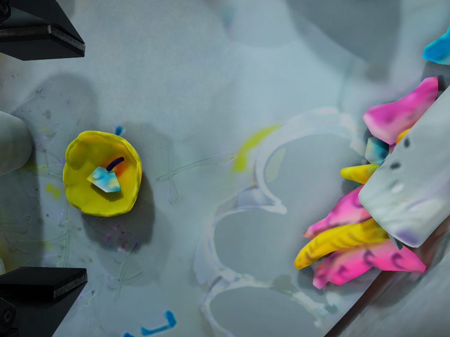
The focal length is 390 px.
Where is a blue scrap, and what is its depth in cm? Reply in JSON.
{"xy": [105, 182], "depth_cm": 26.5}
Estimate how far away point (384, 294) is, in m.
0.237
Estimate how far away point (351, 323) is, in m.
0.250
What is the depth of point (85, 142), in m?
0.265
